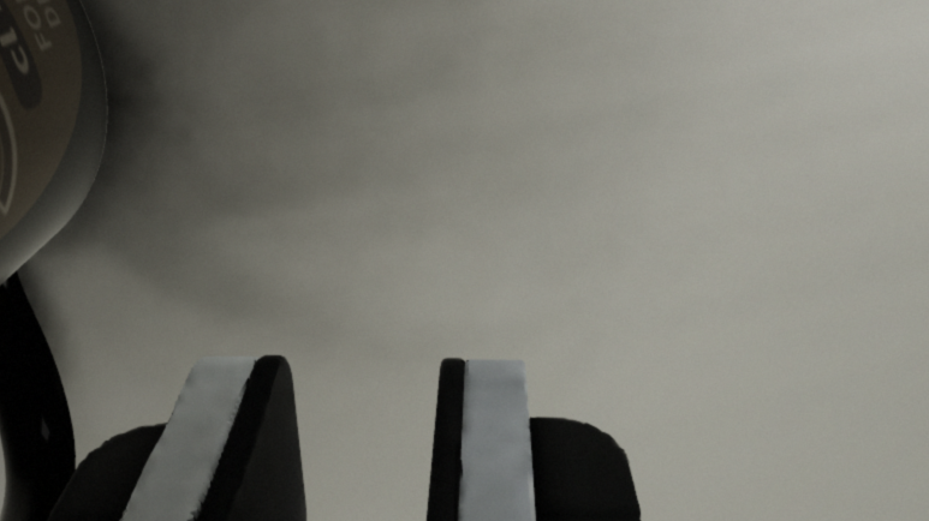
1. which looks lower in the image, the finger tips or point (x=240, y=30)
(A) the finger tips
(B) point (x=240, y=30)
(A) the finger tips
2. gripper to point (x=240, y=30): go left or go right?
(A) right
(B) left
(B) left
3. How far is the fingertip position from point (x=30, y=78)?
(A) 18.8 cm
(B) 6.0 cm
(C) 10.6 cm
(C) 10.6 cm
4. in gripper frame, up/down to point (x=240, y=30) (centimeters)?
1.1 cm up
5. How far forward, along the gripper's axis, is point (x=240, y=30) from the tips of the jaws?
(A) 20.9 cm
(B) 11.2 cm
(B) 11.2 cm
